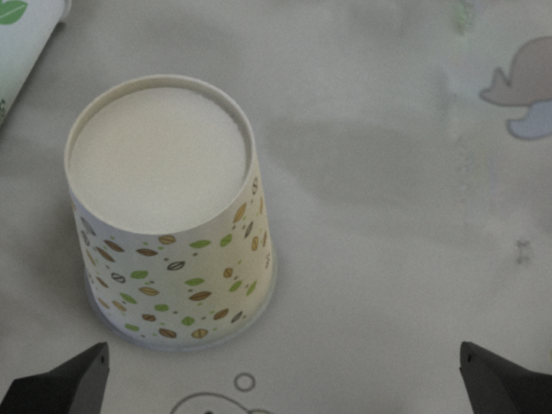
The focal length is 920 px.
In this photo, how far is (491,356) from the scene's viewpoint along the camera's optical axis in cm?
19.0

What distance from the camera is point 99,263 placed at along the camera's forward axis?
0.274 m

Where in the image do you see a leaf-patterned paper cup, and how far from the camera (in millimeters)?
(157,273), 264 millimeters

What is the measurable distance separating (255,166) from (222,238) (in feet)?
0.073

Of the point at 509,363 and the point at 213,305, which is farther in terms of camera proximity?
the point at 213,305

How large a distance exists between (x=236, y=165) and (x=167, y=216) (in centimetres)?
2.5

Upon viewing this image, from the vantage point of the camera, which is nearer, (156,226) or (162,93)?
(156,226)

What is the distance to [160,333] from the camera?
295mm

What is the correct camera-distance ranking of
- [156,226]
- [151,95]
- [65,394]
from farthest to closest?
1. [151,95]
2. [156,226]
3. [65,394]

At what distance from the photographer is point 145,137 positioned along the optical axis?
26.8 centimetres

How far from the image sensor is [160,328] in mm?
292

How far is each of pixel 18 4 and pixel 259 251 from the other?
12.2 centimetres

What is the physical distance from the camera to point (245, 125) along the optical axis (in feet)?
0.875

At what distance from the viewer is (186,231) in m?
0.248

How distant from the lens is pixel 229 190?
0.260 m

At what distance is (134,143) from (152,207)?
0.022 metres

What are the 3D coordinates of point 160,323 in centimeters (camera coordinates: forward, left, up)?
(29.0, 3.6, -3.7)

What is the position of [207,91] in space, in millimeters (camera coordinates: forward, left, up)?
(273, 20, 34)
